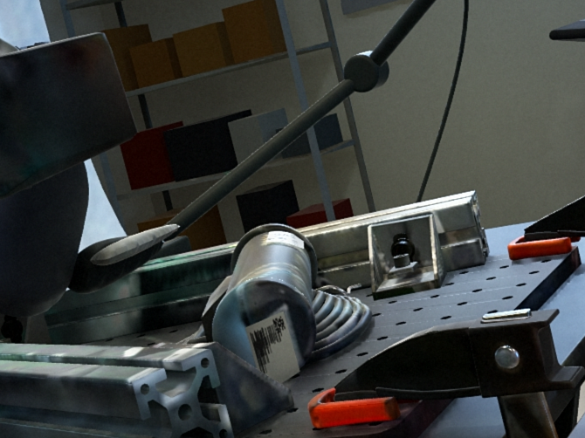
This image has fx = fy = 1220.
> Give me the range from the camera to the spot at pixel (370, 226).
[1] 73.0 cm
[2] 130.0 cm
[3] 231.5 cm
[1]
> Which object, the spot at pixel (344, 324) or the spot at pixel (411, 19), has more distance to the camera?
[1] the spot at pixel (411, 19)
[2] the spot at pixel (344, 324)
[1]
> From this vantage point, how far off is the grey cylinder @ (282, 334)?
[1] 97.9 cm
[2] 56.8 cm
[2]
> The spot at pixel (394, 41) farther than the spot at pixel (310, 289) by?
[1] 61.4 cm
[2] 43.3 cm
[2]
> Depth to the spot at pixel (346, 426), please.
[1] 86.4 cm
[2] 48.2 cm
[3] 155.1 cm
[2]
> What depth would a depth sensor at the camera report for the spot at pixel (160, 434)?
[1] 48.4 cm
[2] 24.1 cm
[1]
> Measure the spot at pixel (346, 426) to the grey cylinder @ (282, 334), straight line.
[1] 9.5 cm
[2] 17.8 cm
[1]
